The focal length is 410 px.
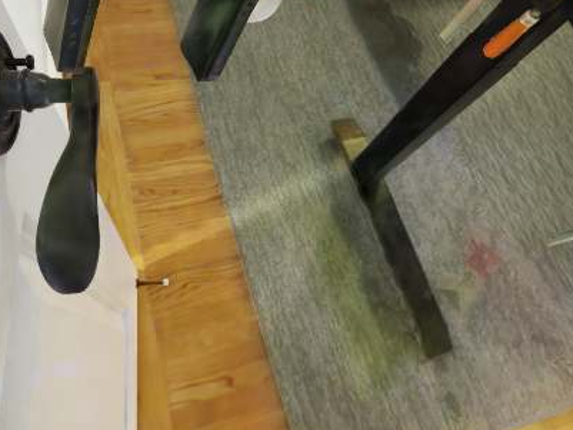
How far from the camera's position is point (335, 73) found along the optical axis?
4.507 ft

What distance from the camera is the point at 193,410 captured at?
986 millimetres

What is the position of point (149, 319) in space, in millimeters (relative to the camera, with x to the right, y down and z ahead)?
(-344, 255, 1015)

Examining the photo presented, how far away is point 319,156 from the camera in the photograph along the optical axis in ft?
4.142

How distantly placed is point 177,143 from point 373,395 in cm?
83.5

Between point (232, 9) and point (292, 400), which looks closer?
point (232, 9)

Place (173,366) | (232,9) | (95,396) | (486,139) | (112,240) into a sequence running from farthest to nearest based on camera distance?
1. (486,139)
2. (173,366)
3. (112,240)
4. (95,396)
5. (232,9)

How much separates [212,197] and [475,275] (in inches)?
30.52

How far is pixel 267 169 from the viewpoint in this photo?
3.963 ft

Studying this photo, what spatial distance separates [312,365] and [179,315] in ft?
1.152

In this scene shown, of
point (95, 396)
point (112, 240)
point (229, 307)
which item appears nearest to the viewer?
point (95, 396)

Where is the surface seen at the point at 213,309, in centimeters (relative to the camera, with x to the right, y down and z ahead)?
(-19.2, 23.5, 106.1)

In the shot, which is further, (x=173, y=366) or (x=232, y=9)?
(x=173, y=366)

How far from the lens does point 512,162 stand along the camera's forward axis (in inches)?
56.22

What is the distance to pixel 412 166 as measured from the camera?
1.331m

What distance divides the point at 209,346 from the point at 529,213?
3.431 feet

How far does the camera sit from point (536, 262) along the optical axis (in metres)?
1.330

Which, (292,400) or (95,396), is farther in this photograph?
(292,400)

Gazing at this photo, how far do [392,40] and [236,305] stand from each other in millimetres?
1072

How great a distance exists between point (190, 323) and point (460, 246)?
80.0 centimetres

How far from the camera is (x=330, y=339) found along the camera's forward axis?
1110 mm

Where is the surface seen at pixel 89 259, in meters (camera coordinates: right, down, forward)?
(-0.080, 0.018, 0.159)

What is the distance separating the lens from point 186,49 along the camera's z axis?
0.148 meters
